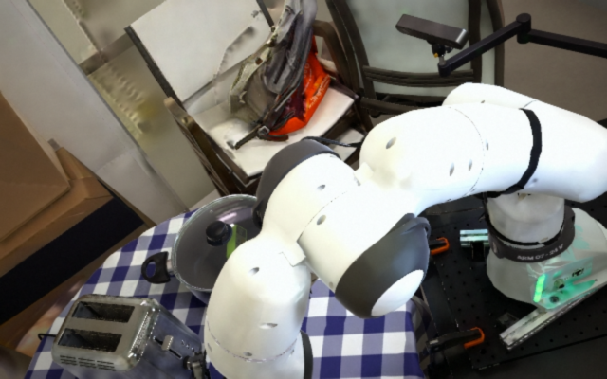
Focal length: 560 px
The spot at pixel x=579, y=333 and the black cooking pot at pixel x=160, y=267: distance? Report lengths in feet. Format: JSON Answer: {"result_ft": 2.7}
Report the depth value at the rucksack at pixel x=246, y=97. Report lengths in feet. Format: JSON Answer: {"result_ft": 5.9}
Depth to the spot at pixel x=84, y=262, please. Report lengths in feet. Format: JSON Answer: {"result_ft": 5.4}
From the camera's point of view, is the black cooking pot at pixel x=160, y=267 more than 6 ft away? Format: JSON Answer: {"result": false}
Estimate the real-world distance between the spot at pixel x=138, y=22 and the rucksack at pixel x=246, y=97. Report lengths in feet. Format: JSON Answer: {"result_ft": 1.4}
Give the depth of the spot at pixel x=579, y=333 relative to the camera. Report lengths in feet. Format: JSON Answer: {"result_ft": 3.2}
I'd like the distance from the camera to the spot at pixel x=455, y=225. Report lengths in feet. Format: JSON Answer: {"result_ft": 3.8}
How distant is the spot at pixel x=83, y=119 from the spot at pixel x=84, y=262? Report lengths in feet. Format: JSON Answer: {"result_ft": 1.8}
